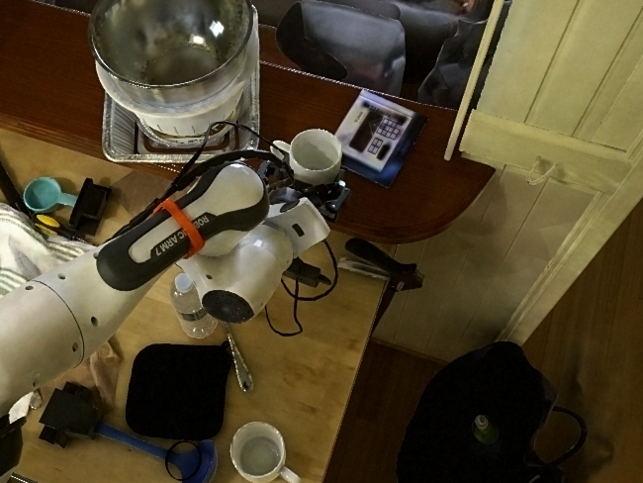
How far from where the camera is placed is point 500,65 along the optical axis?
1.098m

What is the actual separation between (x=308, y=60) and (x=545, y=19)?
37.46 inches

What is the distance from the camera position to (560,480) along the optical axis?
202.6 centimetres

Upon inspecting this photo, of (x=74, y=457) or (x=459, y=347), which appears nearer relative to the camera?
(x=74, y=457)

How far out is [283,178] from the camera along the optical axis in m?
1.198

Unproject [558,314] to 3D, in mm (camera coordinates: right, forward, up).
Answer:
(695, 2366, -211)

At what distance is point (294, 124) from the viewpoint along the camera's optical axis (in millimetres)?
1358

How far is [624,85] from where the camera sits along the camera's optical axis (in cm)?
105.5

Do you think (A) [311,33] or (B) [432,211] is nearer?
(B) [432,211]

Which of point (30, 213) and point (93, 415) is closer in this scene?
point (93, 415)

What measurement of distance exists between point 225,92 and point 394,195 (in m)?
0.330

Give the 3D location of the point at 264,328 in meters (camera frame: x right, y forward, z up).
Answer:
(-0.100, 1.369, -0.151)

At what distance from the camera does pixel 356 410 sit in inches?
88.06

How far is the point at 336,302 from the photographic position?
54.76 inches

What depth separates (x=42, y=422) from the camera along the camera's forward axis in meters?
1.250

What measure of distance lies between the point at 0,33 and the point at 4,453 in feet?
3.067

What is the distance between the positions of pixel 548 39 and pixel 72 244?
0.886 meters
